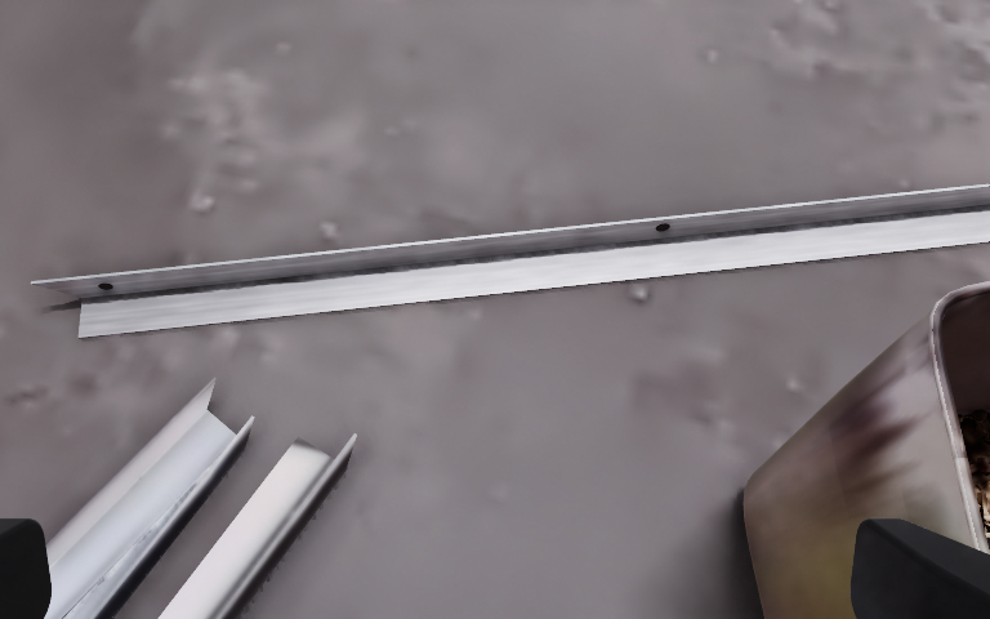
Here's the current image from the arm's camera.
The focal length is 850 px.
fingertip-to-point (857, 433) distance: 15.3 centimetres
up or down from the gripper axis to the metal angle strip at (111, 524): Down
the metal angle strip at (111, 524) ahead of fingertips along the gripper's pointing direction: 20.1 centimetres
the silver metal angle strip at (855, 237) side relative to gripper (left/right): Right
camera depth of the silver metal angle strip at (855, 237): 36.9 centimetres
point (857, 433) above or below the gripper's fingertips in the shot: Above
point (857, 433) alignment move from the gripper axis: Right: 9.5 centimetres / down: 3.3 centimetres
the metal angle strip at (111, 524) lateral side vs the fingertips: Left
